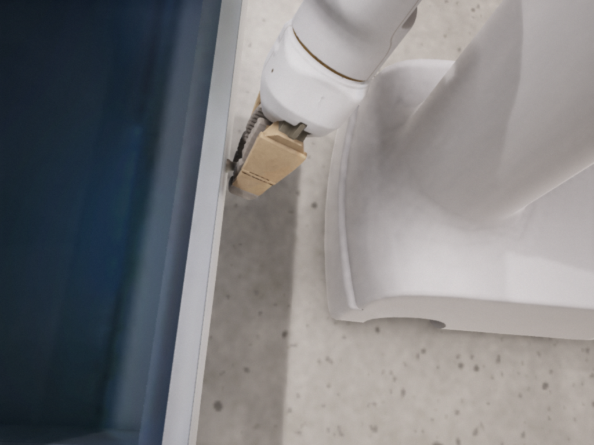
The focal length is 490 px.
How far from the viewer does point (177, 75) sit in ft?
1.786

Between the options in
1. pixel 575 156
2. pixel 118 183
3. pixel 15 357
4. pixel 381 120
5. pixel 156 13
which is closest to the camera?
pixel 575 156

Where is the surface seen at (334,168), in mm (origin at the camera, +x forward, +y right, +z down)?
(824, 64, -92)

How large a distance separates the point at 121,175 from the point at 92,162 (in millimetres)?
33

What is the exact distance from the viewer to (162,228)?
1.617 ft

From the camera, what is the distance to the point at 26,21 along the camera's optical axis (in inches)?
21.15

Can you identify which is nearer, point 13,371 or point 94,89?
point 13,371

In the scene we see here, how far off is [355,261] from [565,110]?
0.371 m

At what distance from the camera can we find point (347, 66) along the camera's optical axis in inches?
14.17

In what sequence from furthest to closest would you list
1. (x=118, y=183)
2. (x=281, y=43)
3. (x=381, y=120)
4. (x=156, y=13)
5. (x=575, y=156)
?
1. (x=381, y=120)
2. (x=156, y=13)
3. (x=118, y=183)
4. (x=575, y=156)
5. (x=281, y=43)

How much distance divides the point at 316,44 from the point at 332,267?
472 millimetres

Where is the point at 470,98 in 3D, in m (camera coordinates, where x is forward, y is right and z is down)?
(0.439, 0.157, -0.112)

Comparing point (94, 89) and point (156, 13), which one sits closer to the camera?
point (94, 89)

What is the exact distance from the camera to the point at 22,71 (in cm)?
52.0

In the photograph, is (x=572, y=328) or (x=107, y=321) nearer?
(x=107, y=321)

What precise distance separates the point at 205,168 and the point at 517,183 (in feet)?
0.985

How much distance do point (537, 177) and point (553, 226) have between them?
0.731ft

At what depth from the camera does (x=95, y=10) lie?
553mm

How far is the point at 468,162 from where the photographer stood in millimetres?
481

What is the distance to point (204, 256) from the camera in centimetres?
37.7

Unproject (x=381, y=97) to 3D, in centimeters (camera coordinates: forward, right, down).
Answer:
(70.7, 12.3, -18.3)

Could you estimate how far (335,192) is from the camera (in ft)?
2.545

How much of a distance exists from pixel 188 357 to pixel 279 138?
0.615 feet
